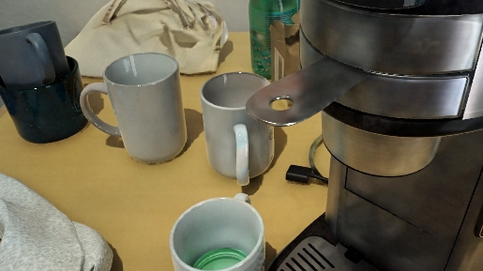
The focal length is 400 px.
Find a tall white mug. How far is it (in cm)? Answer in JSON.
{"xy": [157, 87], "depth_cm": 46.6}
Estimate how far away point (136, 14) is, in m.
0.723
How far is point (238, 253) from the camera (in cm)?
38.9
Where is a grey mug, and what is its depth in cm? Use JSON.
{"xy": [21, 63], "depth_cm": 50.7}
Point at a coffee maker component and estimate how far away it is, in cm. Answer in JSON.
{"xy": [320, 91], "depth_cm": 15.4}
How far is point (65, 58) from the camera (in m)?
0.557
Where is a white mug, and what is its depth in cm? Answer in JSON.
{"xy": [196, 231], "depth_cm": 36.9}
